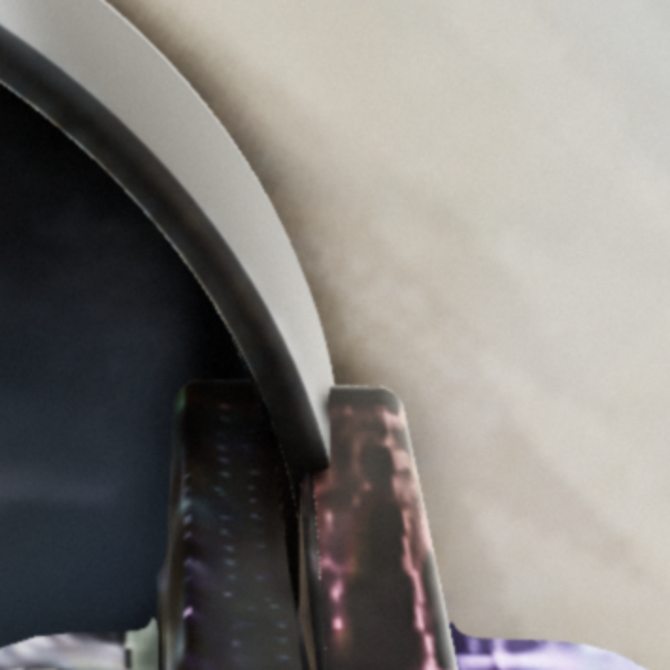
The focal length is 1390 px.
Input: What distance is the surface at x=227, y=278 from the camera at?
Output: 0.080 m.
Input: Say the depth of the surface at x=180, y=429.
Output: 0.090 m.
Input: Camera-to-surface at x=353, y=595 range?
Output: 0.074 m.
Input: Which one is more distant from the lens: the surface at x=68, y=365 or the surface at x=297, y=391?
Output: The surface at x=68, y=365.
Input: Depth estimate for the surface at x=316, y=553, please.
Output: 0.078 m.
Input: What's the distance to the surface at x=70, y=642 from the camera position?
Output: 0.072 m.
Input: Roughly how far is the surface at x=68, y=365 from the surface at x=227, y=278 in the actual scene?
Output: 0.029 m.
